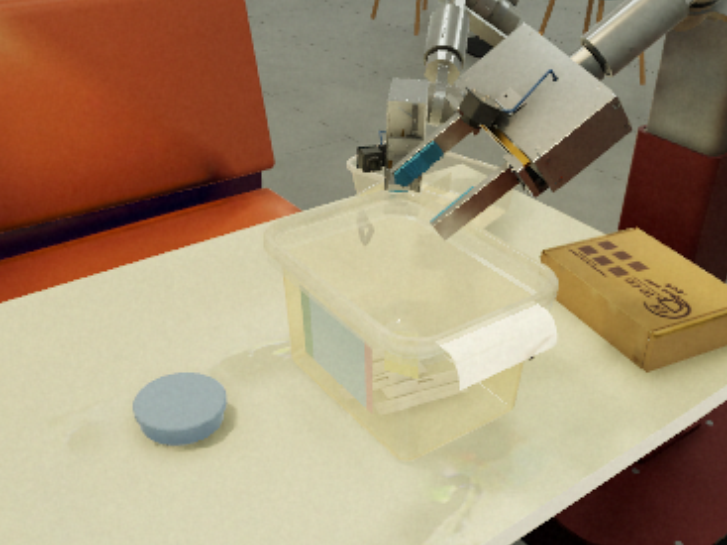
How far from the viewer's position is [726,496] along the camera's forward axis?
1.339 meters

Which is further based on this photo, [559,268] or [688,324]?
[559,268]

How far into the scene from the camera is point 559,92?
0.702 meters

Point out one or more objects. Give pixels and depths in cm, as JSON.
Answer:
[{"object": "blue disc", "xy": [199, 415], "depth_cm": 80.8}, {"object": "brown cardboard box", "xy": [632, 274], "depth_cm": 99.5}]

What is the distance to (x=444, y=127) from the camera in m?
0.769

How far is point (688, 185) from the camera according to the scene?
1.190 meters

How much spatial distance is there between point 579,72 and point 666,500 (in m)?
0.872

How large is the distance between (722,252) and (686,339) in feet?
1.379

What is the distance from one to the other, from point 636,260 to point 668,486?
0.516m

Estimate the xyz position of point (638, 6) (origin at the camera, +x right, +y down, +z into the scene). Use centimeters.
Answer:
(22.8, -21.9, 70.7)

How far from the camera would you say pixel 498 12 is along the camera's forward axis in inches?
52.48

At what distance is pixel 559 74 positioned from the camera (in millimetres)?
713

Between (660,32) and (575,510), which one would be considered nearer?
(660,32)

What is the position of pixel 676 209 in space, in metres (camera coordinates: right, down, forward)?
(0.449, -0.091, 1.217)

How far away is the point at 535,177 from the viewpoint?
2.297ft

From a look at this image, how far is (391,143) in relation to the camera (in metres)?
0.987

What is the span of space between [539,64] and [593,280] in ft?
1.091

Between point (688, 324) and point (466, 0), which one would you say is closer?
point (688, 324)
